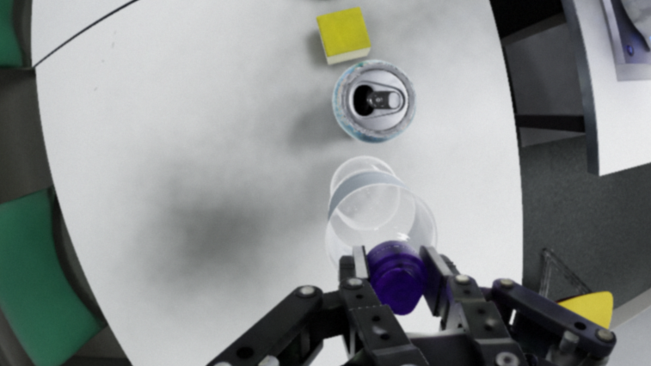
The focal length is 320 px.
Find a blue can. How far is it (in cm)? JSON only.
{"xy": [389, 105], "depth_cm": 21.7}
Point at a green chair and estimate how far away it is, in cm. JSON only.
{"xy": [44, 335], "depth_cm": 52.5}
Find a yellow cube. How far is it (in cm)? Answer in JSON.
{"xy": [335, 36], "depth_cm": 30.9}
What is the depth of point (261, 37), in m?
0.352
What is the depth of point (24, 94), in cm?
64.9
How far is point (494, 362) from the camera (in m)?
0.064
